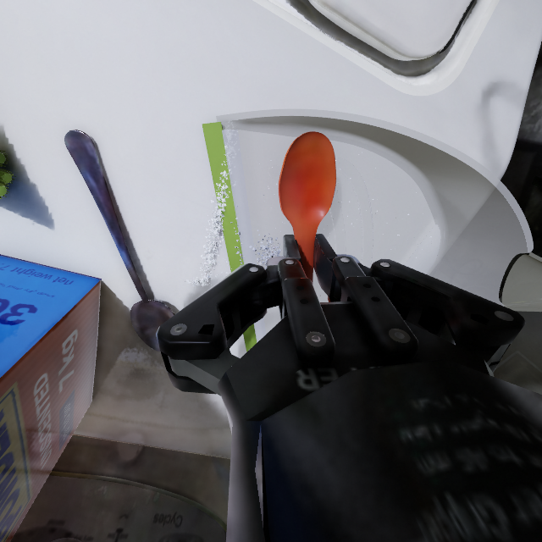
Q: How far across, left or right, is the metal spoon at [146, 310] from the jaws in millimetres?
A: 124 mm to the left
Q: How far forward until the jaws are level with the metal spoon at [146, 310] in millimetres?
A: Around 15 mm
